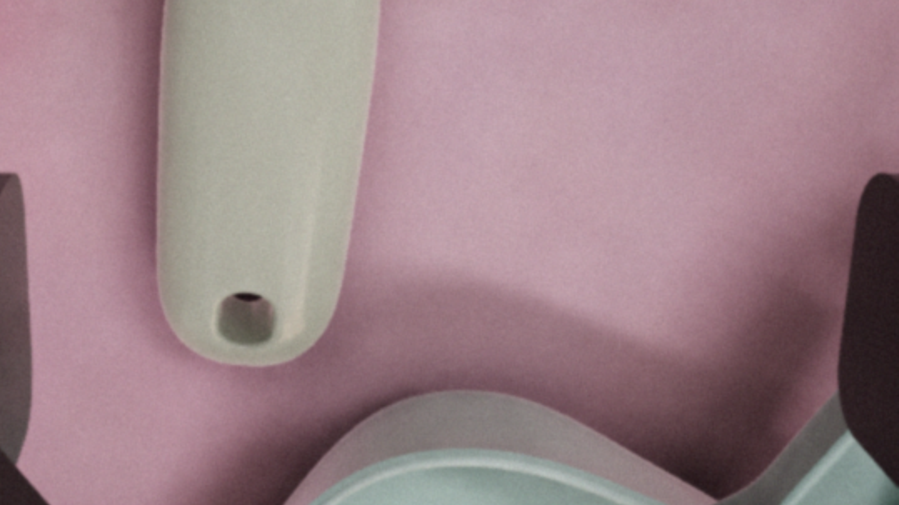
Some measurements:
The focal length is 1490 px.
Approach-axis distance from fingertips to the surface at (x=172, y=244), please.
Roughly 4 inches
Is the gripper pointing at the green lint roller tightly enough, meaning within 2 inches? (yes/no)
Yes
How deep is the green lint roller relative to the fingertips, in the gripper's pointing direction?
Roughly 3 inches
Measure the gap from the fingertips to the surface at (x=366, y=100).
Roughly 3 inches
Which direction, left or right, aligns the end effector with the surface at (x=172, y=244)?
Left
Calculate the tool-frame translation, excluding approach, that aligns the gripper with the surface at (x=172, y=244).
1 inch left, 1 inch down
